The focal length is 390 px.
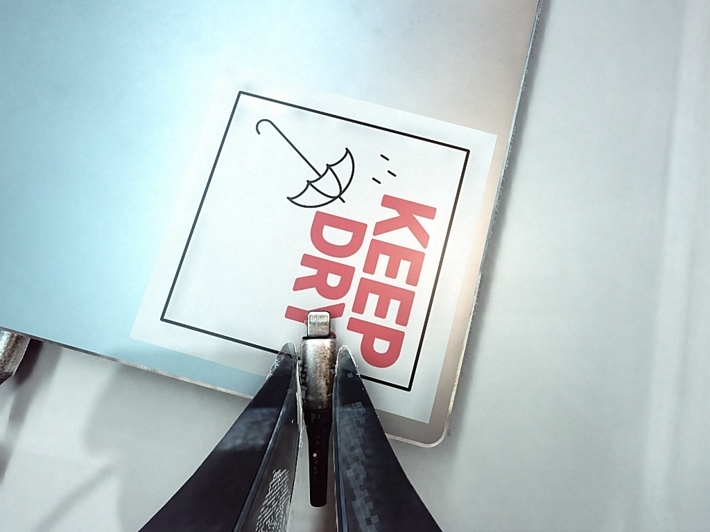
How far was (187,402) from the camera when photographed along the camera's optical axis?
0.435ft

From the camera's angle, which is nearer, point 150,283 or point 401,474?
point 401,474

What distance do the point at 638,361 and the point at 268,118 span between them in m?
0.148

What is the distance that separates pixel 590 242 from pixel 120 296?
0.157 metres

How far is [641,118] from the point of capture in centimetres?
14.7

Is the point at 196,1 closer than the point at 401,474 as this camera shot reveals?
No

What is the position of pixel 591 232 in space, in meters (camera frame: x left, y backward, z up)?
(-0.085, -0.140, 0.012)

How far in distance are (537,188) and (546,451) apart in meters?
0.091

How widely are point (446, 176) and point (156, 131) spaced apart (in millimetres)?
93

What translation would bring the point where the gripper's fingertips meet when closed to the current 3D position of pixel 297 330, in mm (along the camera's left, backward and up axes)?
(6, -5, 10)

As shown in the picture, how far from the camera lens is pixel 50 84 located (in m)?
0.126

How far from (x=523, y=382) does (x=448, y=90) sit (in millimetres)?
100

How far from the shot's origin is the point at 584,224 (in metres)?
0.141

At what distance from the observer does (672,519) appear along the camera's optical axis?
4.97 inches

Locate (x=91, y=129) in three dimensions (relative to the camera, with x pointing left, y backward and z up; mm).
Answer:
(84, -124, 43)

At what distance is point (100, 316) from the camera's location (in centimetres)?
11.5

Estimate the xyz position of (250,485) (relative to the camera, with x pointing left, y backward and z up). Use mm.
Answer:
(18, -67, -38)

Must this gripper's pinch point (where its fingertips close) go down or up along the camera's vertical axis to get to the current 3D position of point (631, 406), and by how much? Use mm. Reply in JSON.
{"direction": "down", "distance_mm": 19}

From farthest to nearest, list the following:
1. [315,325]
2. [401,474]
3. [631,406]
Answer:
[631,406], [315,325], [401,474]

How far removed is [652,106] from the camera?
0.147m

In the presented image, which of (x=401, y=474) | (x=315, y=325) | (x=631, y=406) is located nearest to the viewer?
(x=401, y=474)

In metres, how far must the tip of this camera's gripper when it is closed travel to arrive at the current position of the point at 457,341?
0.041

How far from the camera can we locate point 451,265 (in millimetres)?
117

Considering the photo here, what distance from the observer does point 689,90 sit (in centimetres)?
14.8

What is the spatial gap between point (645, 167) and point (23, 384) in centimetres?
23.4

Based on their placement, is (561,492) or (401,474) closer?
(401,474)

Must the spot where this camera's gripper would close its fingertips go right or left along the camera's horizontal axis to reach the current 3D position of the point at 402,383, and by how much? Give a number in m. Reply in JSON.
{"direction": "right", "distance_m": 0.024}
